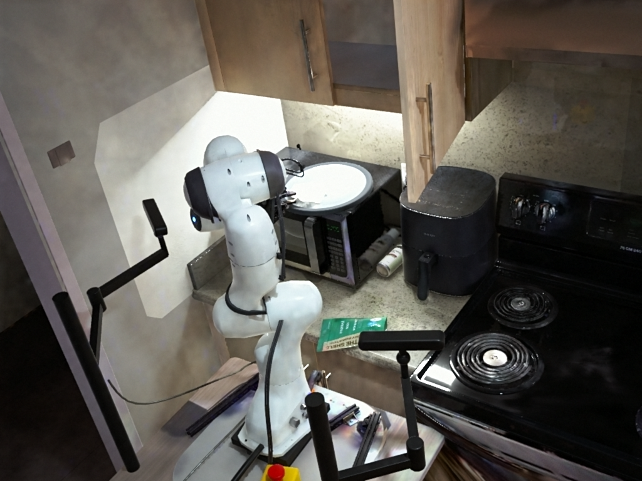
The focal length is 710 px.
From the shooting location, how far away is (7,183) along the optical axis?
1805 millimetres

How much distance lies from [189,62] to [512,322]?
1.204m

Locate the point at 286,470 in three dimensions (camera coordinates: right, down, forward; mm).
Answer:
(-81, 537, 1653)

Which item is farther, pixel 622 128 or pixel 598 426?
pixel 622 128

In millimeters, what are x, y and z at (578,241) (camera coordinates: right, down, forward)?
(708, 3, 1948)

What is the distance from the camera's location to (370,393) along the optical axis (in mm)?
2137

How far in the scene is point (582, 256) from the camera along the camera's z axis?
78.47 inches

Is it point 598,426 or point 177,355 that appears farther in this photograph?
point 177,355

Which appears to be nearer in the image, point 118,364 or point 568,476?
point 568,476

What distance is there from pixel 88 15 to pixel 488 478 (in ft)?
5.122

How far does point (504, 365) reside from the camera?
5.914 ft

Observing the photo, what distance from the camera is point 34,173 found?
1.785 meters

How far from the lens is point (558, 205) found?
1.952 metres

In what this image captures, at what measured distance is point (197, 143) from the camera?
2.230 m

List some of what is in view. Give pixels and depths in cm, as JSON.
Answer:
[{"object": "cabinet door", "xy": [427, 79], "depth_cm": 146.7}]

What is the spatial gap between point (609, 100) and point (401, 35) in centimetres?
80.8

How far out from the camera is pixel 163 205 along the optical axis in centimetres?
217.0

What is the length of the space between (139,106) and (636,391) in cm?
149.7
